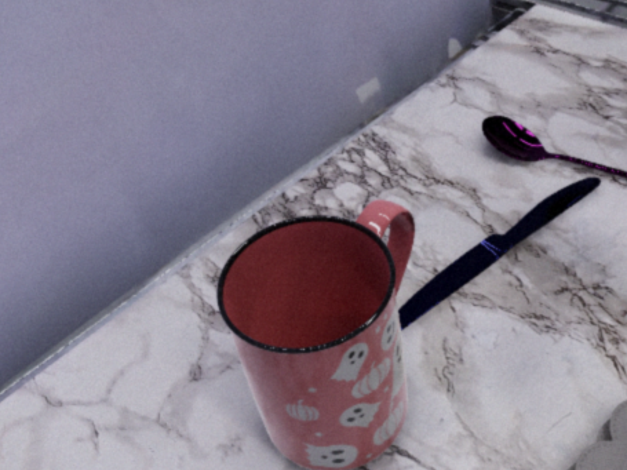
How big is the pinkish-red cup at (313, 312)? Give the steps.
True size ≈ 14.0 cm
Endpoints: (307, 468), (317, 215)
Apparent size = sqrt((317 - 307)^2 + (468 - 215)^2) = 253 px
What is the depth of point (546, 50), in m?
0.683
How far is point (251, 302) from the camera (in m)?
0.386
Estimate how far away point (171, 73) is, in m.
0.518
